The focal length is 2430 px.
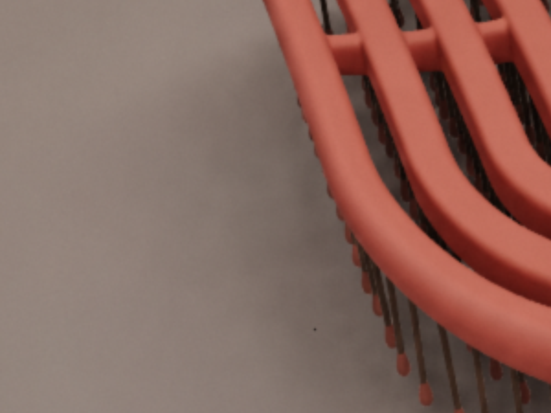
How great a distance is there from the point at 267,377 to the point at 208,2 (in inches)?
3.65

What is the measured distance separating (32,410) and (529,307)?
2.92 inches

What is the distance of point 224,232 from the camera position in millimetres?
339

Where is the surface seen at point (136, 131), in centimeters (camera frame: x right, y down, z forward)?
(-2.1, -1.1, 36.1)

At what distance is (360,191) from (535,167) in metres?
0.022

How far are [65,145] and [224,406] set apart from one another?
0.066 m

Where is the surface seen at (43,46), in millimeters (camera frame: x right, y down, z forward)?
(-37, -25, 382)

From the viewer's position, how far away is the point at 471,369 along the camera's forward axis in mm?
310

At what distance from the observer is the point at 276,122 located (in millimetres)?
359

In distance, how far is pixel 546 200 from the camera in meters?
0.283

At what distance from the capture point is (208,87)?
368mm

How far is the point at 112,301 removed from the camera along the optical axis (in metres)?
0.329

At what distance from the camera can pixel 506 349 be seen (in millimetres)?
271

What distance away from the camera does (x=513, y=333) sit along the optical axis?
270 mm

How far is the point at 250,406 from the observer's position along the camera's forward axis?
0.309 meters

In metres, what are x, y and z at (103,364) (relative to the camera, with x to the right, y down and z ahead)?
(-0.022, 0.021, 0.319)

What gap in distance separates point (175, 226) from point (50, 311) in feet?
0.076
